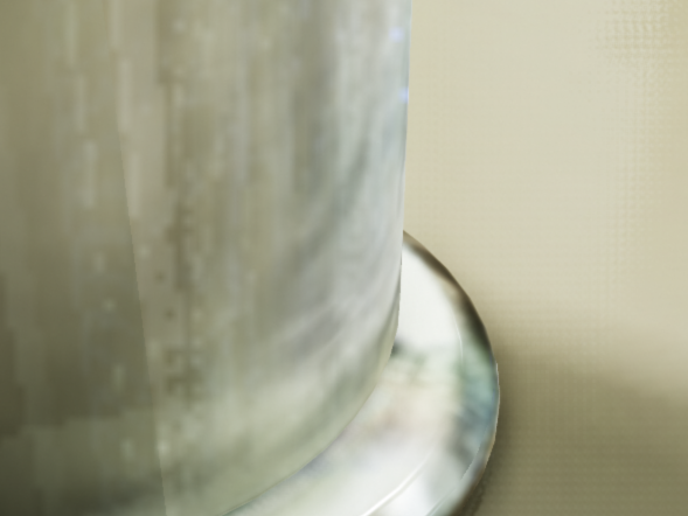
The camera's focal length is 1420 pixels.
Please tell me the depth of point x=54, y=334 as seen from the camera. -> about 21.3 centimeters
closer to camera: point x=669, y=93 or point x=270, y=69? -> point x=270, y=69
How far do you reckon point x=669, y=93 is from point x=421, y=248? -> about 10.3 centimeters
What's the depth to point x=655, y=371? -> about 30.6 centimeters
Depth estimate for point x=470, y=348, please. -> about 29.3 centimeters
I need the actual distance from point x=54, y=334 to point x=270, y=69, not the on-screen one. -> about 5.2 centimeters
What distance is point x=433, y=225 from the camera at? -> about 34.1 centimeters
